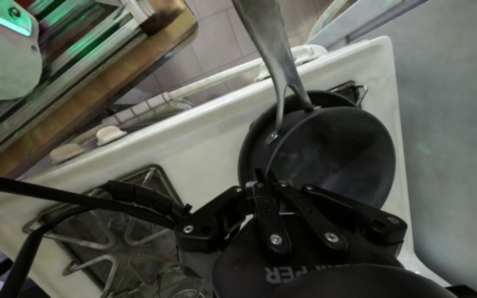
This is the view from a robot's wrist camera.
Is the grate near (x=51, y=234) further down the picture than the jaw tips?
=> Yep
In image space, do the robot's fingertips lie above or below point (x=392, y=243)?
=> Above
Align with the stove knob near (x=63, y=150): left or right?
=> Left
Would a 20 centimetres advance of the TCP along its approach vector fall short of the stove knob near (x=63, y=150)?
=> Nope
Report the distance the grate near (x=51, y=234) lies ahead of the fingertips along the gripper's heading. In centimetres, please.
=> About 5.0 centimetres
